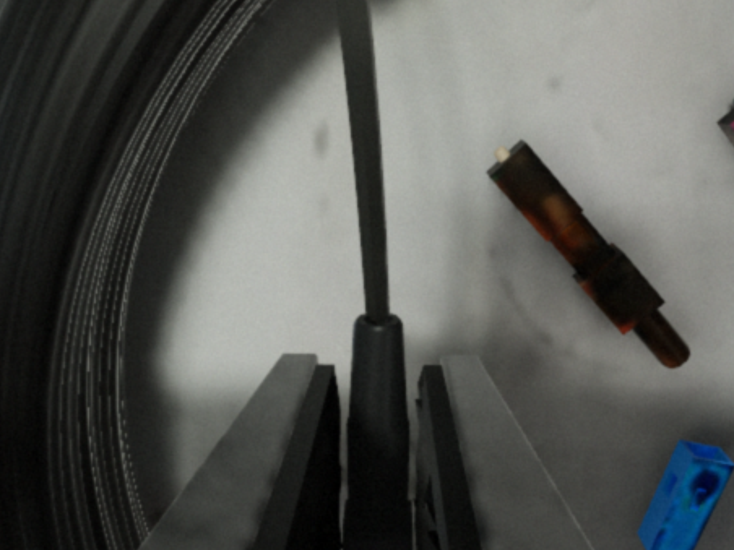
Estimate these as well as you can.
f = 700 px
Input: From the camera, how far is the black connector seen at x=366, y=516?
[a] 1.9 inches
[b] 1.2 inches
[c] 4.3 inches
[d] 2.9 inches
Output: d
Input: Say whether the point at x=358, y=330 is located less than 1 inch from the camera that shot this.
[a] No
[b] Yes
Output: a
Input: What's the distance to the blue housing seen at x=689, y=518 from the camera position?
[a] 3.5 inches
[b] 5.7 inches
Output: b
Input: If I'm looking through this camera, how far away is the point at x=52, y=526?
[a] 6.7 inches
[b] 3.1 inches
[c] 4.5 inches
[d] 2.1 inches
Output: c
